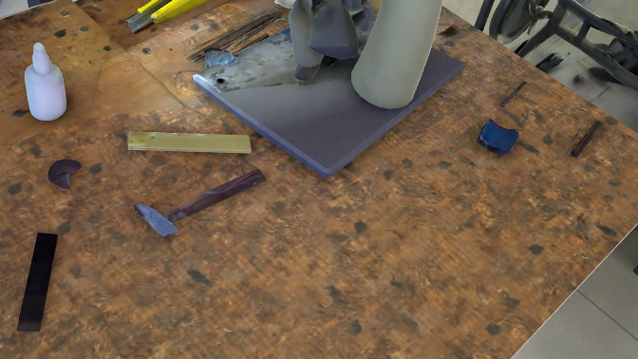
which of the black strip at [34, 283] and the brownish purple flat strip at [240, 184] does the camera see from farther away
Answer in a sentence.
Between the black strip at [34, 283] and the brownish purple flat strip at [240, 184], the object deeper in the scene is the brownish purple flat strip.
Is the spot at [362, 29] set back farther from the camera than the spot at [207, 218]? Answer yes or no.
yes
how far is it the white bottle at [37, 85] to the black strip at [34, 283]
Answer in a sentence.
The white bottle at [37, 85] and the black strip at [34, 283] are 17 centimeters apart.
